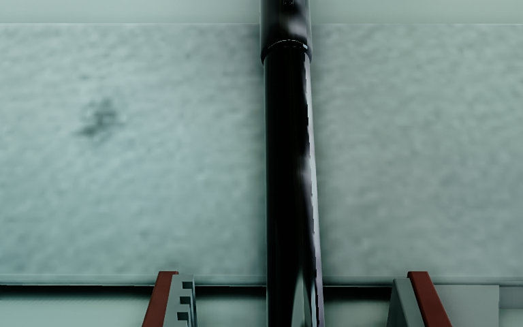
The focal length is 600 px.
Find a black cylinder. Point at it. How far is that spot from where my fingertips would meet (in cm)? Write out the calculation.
Where the fingertips would meet: at (292, 310), depth: about 12.1 cm
Black cylinder: at (293, 223), depth: about 11.9 cm
Ahead = object depth - fingertip depth = 11.9 - 12.1 = -0.2 cm
Right of the fingertips: about 0.0 cm
Down from the fingertips: about -1.8 cm
Distance = sqrt(ahead^2 + right^2 + down^2) = sqrt((-0.2)^2 + 0.0^2 + (-1.8)^2) = 1.8 cm
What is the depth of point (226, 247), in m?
0.128
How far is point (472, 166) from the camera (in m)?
0.138
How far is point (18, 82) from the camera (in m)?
0.151
